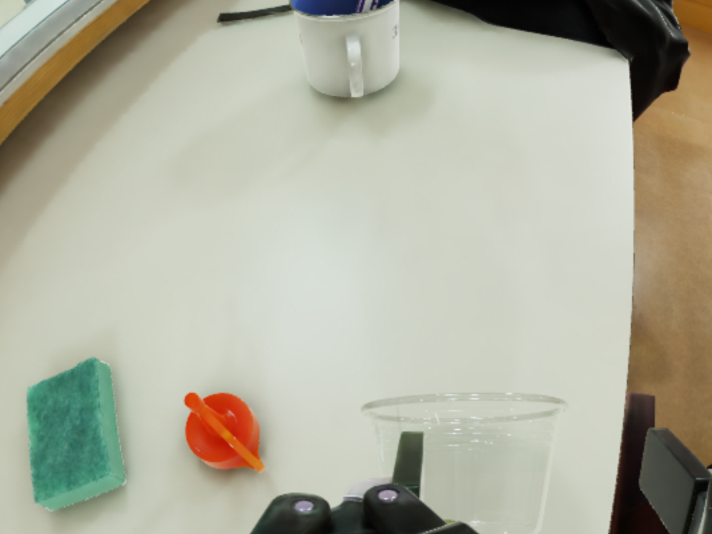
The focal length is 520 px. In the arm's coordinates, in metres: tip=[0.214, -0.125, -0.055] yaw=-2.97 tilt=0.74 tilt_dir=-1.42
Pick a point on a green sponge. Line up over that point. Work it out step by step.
Green sponge: pixel (59, 412)
Spot straight below the gripper: (514, 475)
Gap right in the image ≈ -0.260 m
Gap up in the image ≈ 0.033 m
Image right, in the arm's axes = (cos(yaw), sin(yaw)) = (cos(-2.97), sin(-2.97)) = (-0.985, -0.171)
Image up, in the arm's axes = (-sin(yaw), cos(yaw)) = (0.171, -0.985)
Move = gap right × image right + gap up × image up = -0.260 × (-0.985, -0.171) + 0.033 × (0.171, -0.985) = (0.262, 0.012) m
Target = tip + move = (0.214, -0.125) + (0.262, 0.012) = (0.476, -0.113) m
Distance to move = √(0.262² + 0.012²) = 0.262 m
Lined up already (within 0.02 m)? 0.262 ≥ 0.02, so no
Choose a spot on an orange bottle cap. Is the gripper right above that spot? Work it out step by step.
Orange bottle cap: pixel (224, 446)
Spot straight below the gripper: (514, 475)
Gap right in the image ≈ -0.144 m
Gap up in the image ≈ 0.024 m
Image right, in the arm's axes = (cos(yaw), sin(yaw)) = (cos(-2.97), sin(-2.97)) = (-0.985, -0.171)
Image up, in the arm's axes = (-sin(yaw), cos(yaw)) = (0.171, -0.985)
Move = gap right × image right + gap up × image up = -0.144 × (-0.985, -0.171) + 0.024 × (0.171, -0.985) = (0.146, 0.001) m
Target = tip + move = (0.214, -0.125) + (0.146, 0.001) = (0.360, -0.124) m
Distance to move = √(0.146² + 0.001²) = 0.146 m
Lined up (within 0.02 m)? 0.146 ≥ 0.02, so no
